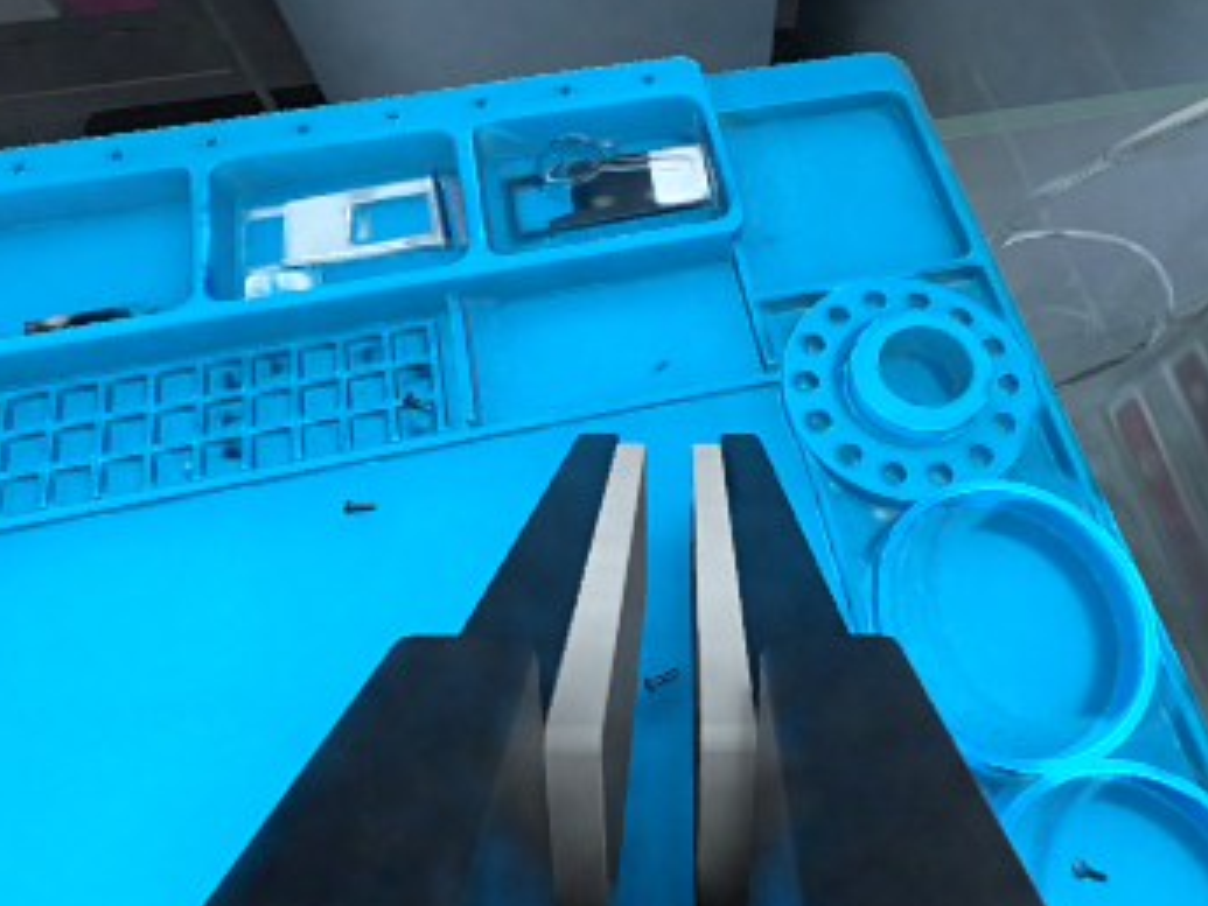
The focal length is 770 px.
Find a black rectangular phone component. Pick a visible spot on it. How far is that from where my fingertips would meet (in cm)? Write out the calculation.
Where the fingertips would meet: at (668, 514), depth ≈ 8.8 cm
Black rectangular phone component: at (656, 187), depth ≈ 13.5 cm
Forward = object depth − fingertip depth = 13.5 − 8.8 = 4.7 cm
Right of the fingertips ≈ -0.5 cm
Down from the fingertips ≈ -5.6 cm
Total distance = √(forward² + right² + down²) = √(4.7² + (-0.5)² + (-5.6)²) = 7.3 cm
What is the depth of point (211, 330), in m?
0.12
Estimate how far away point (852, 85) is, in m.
0.14
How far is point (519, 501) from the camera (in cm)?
11.5
